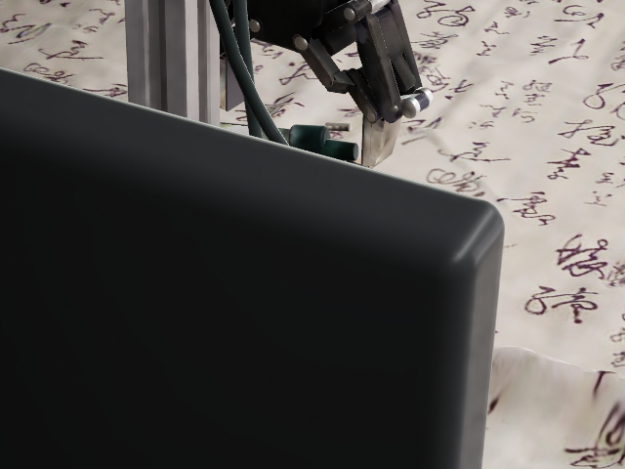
What's the range from the camera to the point at (370, 239) (centimeters)?
Answer:
34.5 centimeters.
Work out how far the point at (569, 218) is from the camera's viewpoint. Use centimeters.
Answer:
114.4 centimeters.
From this vantage point, how far off is the point at (572, 116) (centimeters)?
Answer:
125.4 centimeters.
What's the range from the camera to the point at (593, 385) (centimeters)?
Answer:
95.5 centimeters.
am i right that the point at (222, 289) is further from camera than the point at (581, 345)
Answer:
No.
i need the depth for the point at (483, 64)
Use centimeters.
Answer:
130.5 centimeters.
In the actual world, the point at (572, 116) is how far from the point at (581, 345) (centimeters)?
Answer:
25.9 centimeters.
Find the distance between the point at (593, 385) and the point at (483, 64). Use centimeters.
Answer:
40.3 centimeters.
